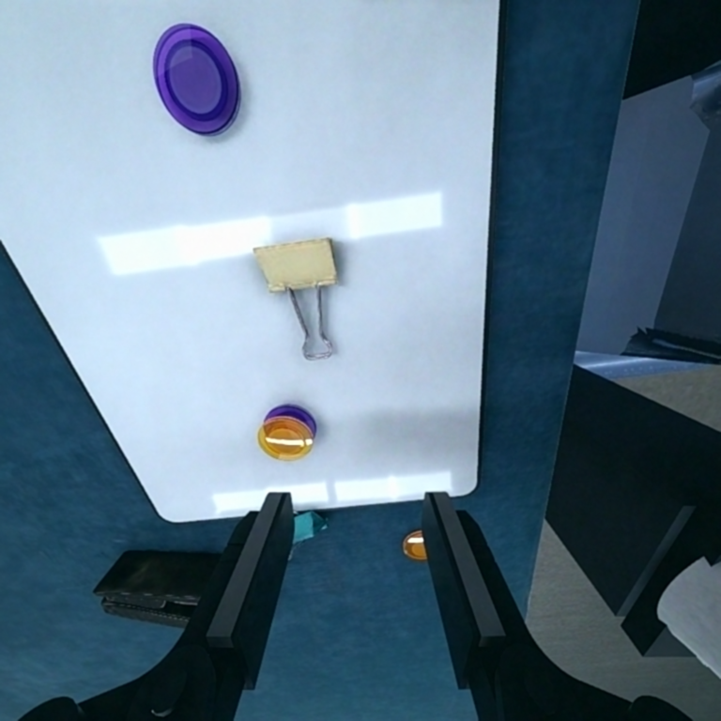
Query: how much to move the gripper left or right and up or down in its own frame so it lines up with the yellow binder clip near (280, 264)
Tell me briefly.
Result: Go 33 mm left and 81 mm up.
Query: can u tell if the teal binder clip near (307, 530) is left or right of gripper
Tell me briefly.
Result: left
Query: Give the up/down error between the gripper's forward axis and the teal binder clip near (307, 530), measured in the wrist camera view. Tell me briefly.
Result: Nudge it 81 mm down.
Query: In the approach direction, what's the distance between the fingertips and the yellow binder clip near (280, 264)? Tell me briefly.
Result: I'd say 55 mm.
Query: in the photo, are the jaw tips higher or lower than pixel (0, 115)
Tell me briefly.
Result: In the photo, the jaw tips appear lower than pixel (0, 115).
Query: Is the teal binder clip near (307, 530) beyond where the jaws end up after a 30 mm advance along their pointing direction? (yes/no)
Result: Yes
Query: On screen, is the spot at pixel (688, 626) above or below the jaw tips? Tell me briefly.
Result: The spot at pixel (688, 626) appears below the jaw tips in the photo.
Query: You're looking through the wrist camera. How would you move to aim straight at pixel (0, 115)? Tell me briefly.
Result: Just 140 mm left and 136 mm up.
